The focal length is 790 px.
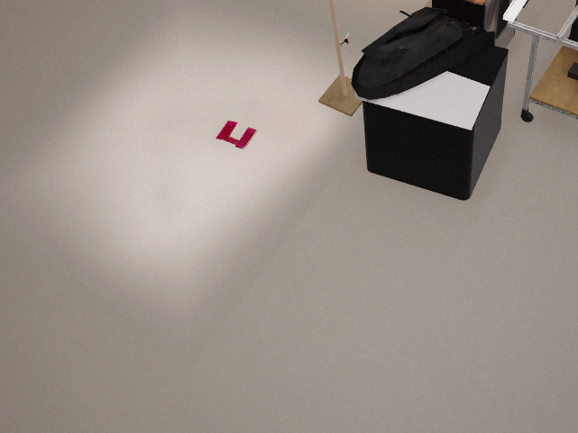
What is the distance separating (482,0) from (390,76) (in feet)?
1.660

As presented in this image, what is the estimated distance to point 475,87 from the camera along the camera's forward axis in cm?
289.3

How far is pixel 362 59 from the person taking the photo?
3.033 metres

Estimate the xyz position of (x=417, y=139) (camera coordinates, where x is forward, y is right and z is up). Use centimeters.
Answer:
(300.6, 49.3, 29.7)

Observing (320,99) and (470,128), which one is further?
(320,99)

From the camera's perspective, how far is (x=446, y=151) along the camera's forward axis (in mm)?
2988

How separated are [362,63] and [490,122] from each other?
0.561 m

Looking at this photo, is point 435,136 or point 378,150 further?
point 378,150

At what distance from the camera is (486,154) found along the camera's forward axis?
10.671ft

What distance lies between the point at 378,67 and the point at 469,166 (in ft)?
1.692

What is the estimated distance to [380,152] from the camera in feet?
10.508

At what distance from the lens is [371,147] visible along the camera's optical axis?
3.197 m

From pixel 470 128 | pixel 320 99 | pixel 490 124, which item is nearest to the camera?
pixel 470 128

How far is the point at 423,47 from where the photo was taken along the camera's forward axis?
9.736ft

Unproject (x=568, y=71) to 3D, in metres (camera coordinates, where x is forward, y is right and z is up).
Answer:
(3.224, 1.148, 0.596)

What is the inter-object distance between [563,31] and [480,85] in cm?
36.7

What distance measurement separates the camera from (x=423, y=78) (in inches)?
115.57
